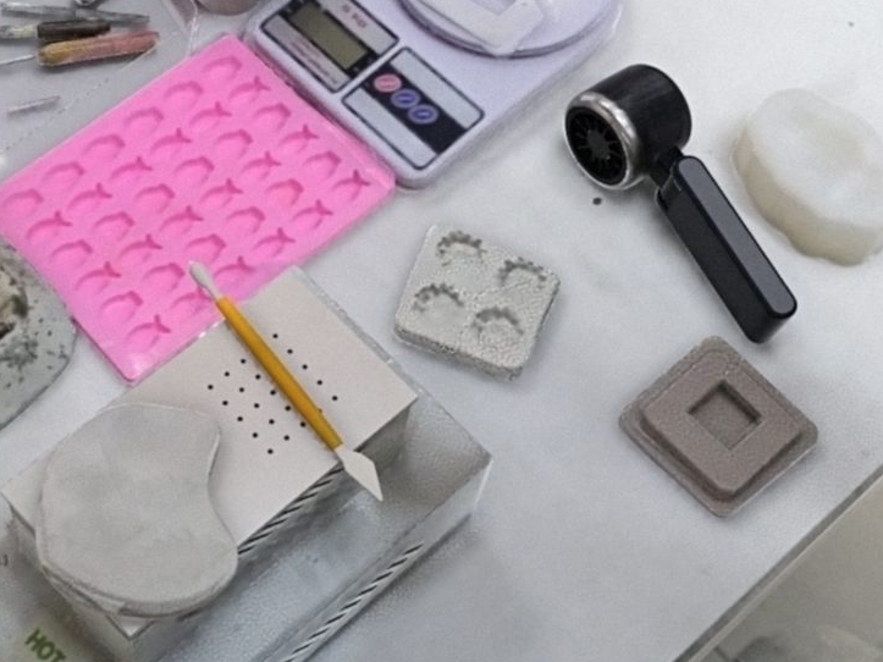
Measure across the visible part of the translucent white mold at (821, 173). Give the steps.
Actual span ≈ 8.2 cm
Opposite edges: (774, 229), (866, 121)
Span in pixels = √((866 − 774)² + (229 − 121)²) = 142 px
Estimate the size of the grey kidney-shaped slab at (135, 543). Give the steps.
Actual span ≈ 9.6 cm
Opposite edges: (117, 405), (146, 620)
Span in pixels = √((146 − 117)² + (620 − 405)²) = 217 px
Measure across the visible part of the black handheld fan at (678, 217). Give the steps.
Actual span ≈ 16.5 cm
Opposite edges: (603, 79), (743, 335)
Span in pixels = √((743 − 603)² + (335 − 79)²) = 292 px
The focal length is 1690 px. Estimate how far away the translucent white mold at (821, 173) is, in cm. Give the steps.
Depth = focal length × actual span / span in pixels = 1690 × 8.2 / 142 = 97.6 cm
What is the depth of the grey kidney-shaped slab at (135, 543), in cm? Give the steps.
Depth = focal length × actual span / span in pixels = 1690 × 9.6 / 217 = 74.8 cm
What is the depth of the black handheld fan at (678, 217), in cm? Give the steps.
Depth = focal length × actual span / span in pixels = 1690 × 16.5 / 292 = 95.5 cm
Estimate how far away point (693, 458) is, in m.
0.897
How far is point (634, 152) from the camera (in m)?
0.945
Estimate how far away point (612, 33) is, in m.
1.044
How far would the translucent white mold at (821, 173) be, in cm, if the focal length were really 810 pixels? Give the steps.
Depth = focal length × actual span / span in pixels = 810 × 8.2 / 142 = 46.8 cm
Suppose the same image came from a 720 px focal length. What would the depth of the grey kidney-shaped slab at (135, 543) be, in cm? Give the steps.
Depth = focal length × actual span / span in pixels = 720 × 9.6 / 217 = 31.9 cm
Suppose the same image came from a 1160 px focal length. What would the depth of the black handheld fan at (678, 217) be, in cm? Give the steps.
Depth = focal length × actual span / span in pixels = 1160 × 16.5 / 292 = 65.5 cm
